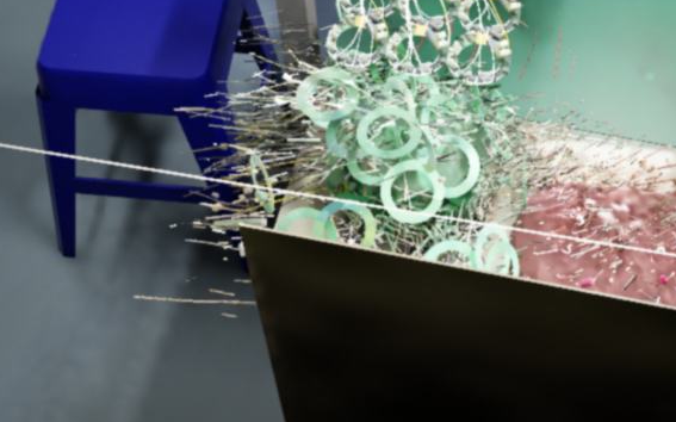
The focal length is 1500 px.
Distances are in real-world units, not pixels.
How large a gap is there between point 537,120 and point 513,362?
0.981ft

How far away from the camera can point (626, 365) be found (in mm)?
1572

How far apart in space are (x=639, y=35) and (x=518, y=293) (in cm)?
47.1

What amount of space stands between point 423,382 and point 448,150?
28.0 centimetres

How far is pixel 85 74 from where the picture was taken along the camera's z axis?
2210 mm

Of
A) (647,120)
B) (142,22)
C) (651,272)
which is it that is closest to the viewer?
(651,272)

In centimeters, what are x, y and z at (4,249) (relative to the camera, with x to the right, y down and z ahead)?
(-57.2, 6.6, 258.3)

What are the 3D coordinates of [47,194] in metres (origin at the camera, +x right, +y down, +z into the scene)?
(-0.510, -0.028, 2.642)

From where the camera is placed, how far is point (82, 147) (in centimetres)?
269.6

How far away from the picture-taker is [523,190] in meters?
1.679

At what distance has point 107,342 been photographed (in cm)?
246.9

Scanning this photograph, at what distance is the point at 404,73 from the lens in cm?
160.8

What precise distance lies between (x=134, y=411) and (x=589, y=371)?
1.002 m

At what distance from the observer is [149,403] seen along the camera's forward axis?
240.3 centimetres

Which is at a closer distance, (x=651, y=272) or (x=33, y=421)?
(x=651, y=272)

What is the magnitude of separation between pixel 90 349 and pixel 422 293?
1055 millimetres

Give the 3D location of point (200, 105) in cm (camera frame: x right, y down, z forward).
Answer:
(-20.3, -15.6, 222.5)

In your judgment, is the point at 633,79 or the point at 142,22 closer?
the point at 633,79

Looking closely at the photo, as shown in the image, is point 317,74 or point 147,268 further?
point 147,268

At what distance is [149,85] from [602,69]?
2.371 ft

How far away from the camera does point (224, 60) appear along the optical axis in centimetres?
226.2

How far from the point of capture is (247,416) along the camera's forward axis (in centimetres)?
238.0

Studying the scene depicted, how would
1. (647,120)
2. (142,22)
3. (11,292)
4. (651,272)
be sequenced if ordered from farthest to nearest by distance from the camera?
1. (11,292)
2. (142,22)
3. (647,120)
4. (651,272)
